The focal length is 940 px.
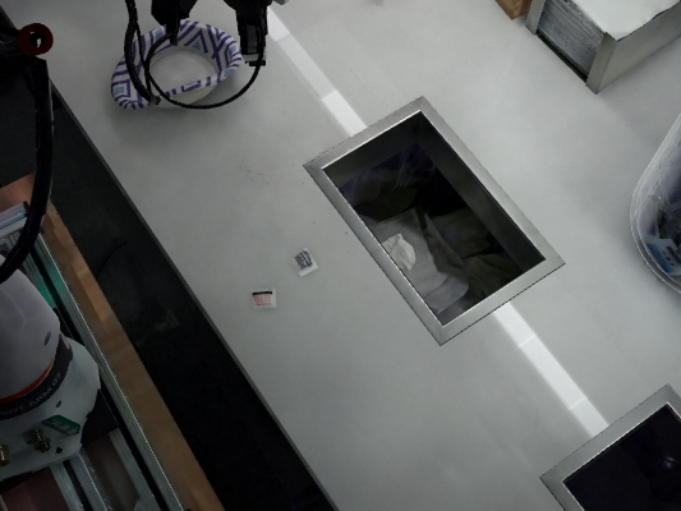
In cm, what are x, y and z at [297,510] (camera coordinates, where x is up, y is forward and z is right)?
(-31.2, 114.3, -5.3)

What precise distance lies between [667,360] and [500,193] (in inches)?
11.01

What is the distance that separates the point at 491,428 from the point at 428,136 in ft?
1.319

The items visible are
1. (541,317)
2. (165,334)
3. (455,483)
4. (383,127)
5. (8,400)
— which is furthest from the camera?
(165,334)

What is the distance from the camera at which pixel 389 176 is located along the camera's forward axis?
1461mm

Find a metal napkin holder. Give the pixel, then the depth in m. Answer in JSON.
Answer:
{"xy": [610, 59], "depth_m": 1.157}

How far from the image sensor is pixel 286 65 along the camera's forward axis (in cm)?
124.5

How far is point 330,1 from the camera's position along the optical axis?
128.8 centimetres

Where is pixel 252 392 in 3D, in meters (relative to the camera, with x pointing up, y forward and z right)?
(-0.180, 1.227, -0.116)

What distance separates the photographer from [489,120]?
3.972 ft

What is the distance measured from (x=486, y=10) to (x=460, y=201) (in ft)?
1.115

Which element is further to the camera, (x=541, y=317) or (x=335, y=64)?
(x=335, y=64)

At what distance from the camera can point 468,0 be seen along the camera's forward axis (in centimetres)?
129.0

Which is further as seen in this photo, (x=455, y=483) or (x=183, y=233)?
(x=183, y=233)

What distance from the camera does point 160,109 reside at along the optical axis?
1.216 m

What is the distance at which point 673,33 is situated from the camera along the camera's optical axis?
1.236 metres

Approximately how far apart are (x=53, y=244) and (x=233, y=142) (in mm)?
285

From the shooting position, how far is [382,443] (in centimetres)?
103.9
